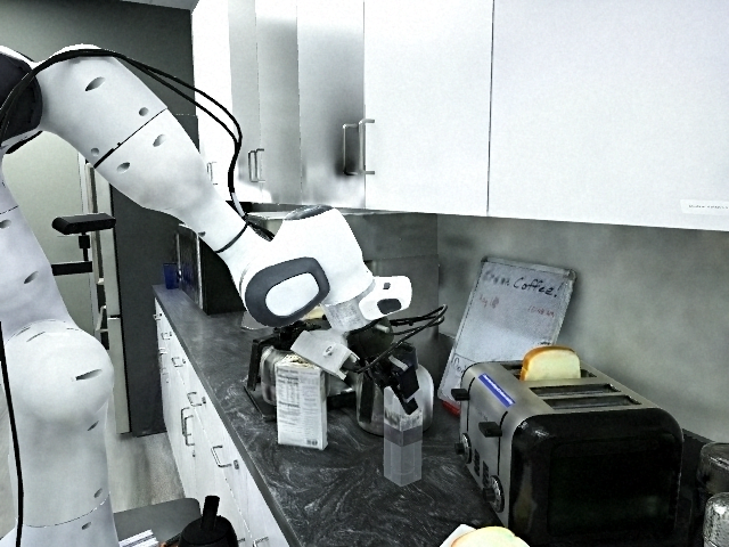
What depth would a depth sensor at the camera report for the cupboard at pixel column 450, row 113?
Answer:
828 millimeters
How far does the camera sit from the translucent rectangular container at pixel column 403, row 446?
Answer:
825 millimeters
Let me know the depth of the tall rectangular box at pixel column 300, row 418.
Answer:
1013 millimeters
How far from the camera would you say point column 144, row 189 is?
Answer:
601 millimeters
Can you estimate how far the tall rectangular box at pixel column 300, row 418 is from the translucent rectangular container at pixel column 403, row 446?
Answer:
265 millimeters
